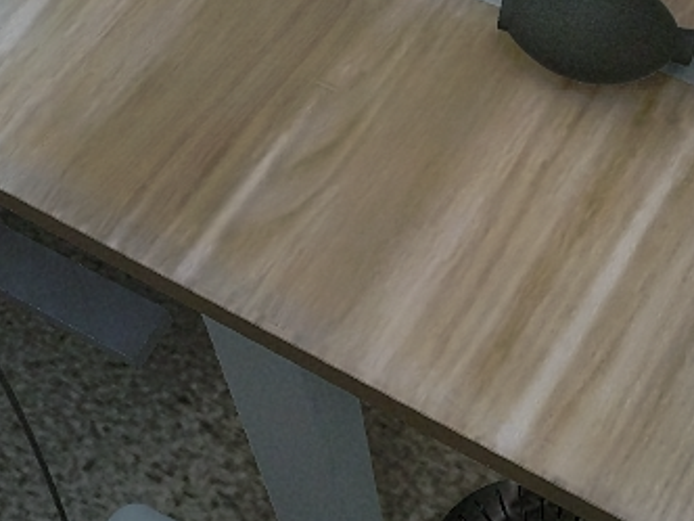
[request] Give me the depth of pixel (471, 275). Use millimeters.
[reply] 691 mm
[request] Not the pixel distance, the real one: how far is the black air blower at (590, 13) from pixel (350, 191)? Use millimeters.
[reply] 141 mm
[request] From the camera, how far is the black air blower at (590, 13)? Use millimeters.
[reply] 691 mm
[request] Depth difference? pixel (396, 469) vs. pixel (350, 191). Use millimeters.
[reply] 855 mm
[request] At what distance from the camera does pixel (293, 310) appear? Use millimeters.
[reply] 692 mm
